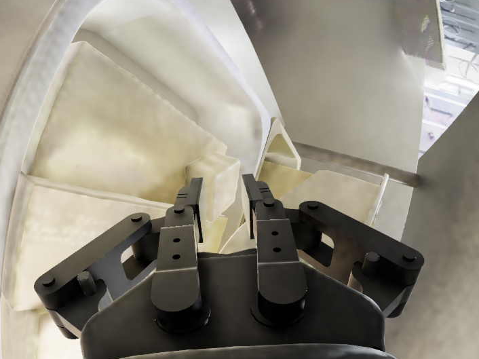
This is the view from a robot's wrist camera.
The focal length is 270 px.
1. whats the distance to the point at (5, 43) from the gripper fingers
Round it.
19 cm
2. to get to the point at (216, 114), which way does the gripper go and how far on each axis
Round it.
left: 0 cm, up: 1 cm, forward: 22 cm
